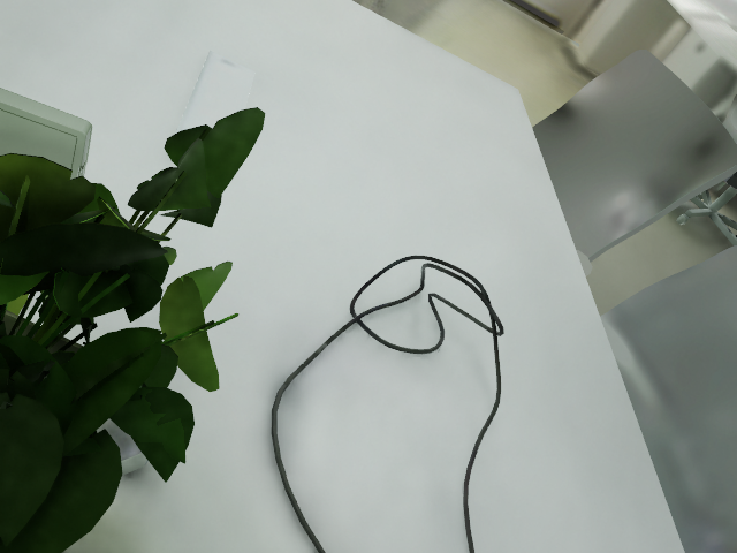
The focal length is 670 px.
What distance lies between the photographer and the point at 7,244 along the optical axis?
0.826ft

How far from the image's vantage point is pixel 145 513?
17.76 inches

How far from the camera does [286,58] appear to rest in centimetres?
101.9

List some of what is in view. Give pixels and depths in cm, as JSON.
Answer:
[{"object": "black cable", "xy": [288, 493], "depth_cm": 50.9}, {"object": "green potted plant", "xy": [39, 233], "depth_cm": 25.1}]

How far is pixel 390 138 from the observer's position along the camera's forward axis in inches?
39.52

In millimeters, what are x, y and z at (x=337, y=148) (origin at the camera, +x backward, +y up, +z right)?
(-909, 174, -41)

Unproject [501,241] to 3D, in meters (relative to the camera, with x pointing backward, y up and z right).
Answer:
(-0.951, 0.050, 0.189)

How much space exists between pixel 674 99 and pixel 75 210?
5.315 feet

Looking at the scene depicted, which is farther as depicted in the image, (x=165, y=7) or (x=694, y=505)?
(x=165, y=7)

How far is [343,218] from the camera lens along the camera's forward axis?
0.801 metres

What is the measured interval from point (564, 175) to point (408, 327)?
1.129 m

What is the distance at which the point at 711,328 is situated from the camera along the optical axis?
0.890 metres

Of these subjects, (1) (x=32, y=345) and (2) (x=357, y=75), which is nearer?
(1) (x=32, y=345)

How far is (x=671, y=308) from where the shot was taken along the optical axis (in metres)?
0.924

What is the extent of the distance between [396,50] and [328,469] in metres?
0.932

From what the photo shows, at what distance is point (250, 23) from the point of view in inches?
41.00

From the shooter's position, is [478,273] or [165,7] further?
[165,7]

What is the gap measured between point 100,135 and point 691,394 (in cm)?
78.3
